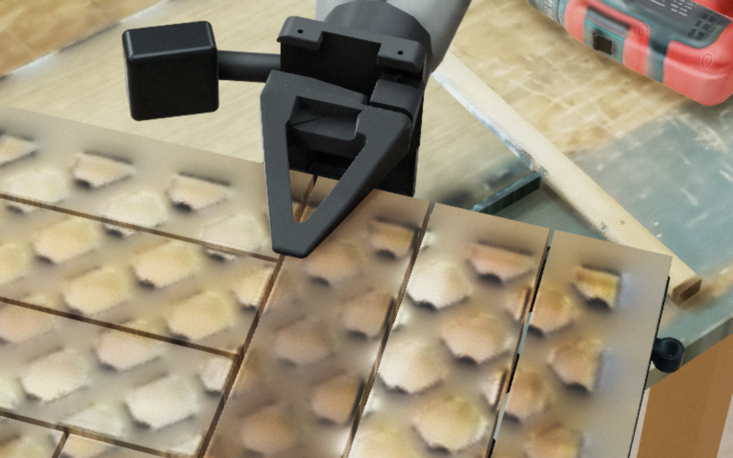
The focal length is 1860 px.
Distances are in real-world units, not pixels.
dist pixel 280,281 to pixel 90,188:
3.8 inches
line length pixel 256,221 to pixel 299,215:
0.8 inches
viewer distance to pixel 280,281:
30.2 inches
